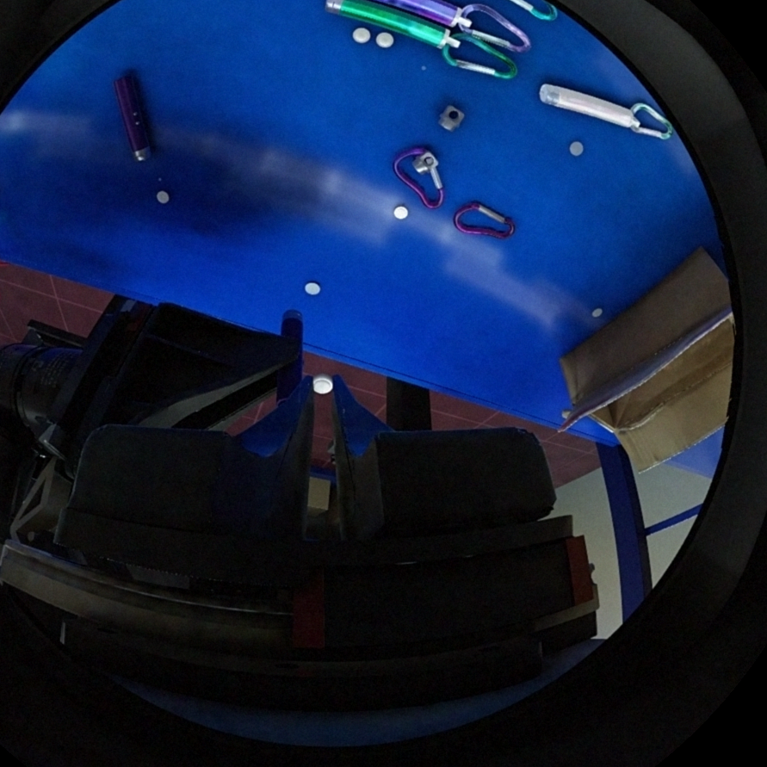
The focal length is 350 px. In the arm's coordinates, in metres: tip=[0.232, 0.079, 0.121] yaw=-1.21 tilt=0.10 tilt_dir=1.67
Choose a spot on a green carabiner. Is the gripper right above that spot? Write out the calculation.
Green carabiner: at (495, 53)
Spot straight below the gripper: (344, 216)
Offset right in the picture ~ 0.080 m
Offset up in the picture ~ 0.124 m
Picture right, in the arm's axes = (cos(yaw), sin(yaw)) = (cos(-1.21), sin(-1.21)) = (0.353, -0.936)
Picture up, in the arm's axes = (-sin(yaw), cos(yaw)) = (0.936, 0.353)
Move = offset right * picture right + offset up * picture up = 0.080 * (0.353, -0.936) + 0.124 * (0.936, 0.353) = (0.144, -0.031) m
New position = tip + move = (0.232, 0.079) + (0.144, -0.031) = (0.376, 0.048) m
Distance to move = sqrt(0.144**2 + (-0.031)**2) = 0.147 m
Lined up (within 0.02 m)? 0.147 >= 0.02, so no
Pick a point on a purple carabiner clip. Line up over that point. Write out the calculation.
Purple carabiner clip: at (436, 180)
Spot straight below the gripper: (344, 216)
Offset right in the picture ~ 0.058 m
Offset up in the picture ~ 0.035 m
Picture right, in the arm's axes = (cos(yaw), sin(yaw)) = (cos(-1.21), sin(-1.21)) = (0.353, -0.936)
Picture up, in the arm's axes = (-sin(yaw), cos(yaw)) = (0.936, 0.353)
Move = offset right * picture right + offset up * picture up = 0.058 * (0.353, -0.936) + 0.035 * (0.936, 0.353) = (0.053, -0.042) m
New position = tip + move = (0.232, 0.079) + (0.053, -0.042) = (0.285, 0.037) m
Distance to move = sqrt(0.053**2 + (-0.042)**2) = 0.068 m
Already lined up (within 0.02 m)? 0.068 >= 0.02, so no
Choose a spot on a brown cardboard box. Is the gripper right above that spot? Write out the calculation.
Brown cardboard box: at (671, 354)
Spot straight below the gripper: (344, 216)
Offset right in the picture ~ 0.249 m
Offset up in the picture ~ -0.015 m
Picture right, in the arm's axes = (cos(yaw), sin(yaw)) = (cos(-1.21), sin(-1.21)) = (0.353, -0.936)
Picture up, in the arm's axes = (-sin(yaw), cos(yaw)) = (0.936, 0.353)
Move = offset right * picture right + offset up * picture up = 0.249 * (0.353, -0.936) + (-0.015) * (0.936, 0.353) = (0.074, -0.238) m
New position = tip + move = (0.232, 0.079) + (0.074, -0.238) = (0.306, -0.159) m
Distance to move = sqrt(0.074**2 + (-0.238)**2) = 0.249 m
Lined up (within 0.02 m)? 0.249 >= 0.02, so no
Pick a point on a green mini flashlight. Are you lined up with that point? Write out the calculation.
Green mini flashlight: at (421, 32)
Spot straight below the gripper: (344, 216)
Offset right in the picture ~ 0.038 m
Offset up in the picture ~ 0.128 m
Picture right, in the arm's axes = (cos(yaw), sin(yaw)) = (cos(-1.21), sin(-1.21)) = (0.353, -0.936)
Picture up, in the arm's axes = (-sin(yaw), cos(yaw)) = (0.936, 0.353)
Move = offset right * picture right + offset up * picture up = 0.038 * (0.353, -0.936) + 0.128 * (0.936, 0.353) = (0.133, 0.010) m
New position = tip + move = (0.232, 0.079) + (0.133, 0.010) = (0.365, 0.089) m
Distance to move = sqrt(0.133**2 + 0.010**2) = 0.133 m
Lined up (within 0.02 m)? 0.133 >= 0.02, so no
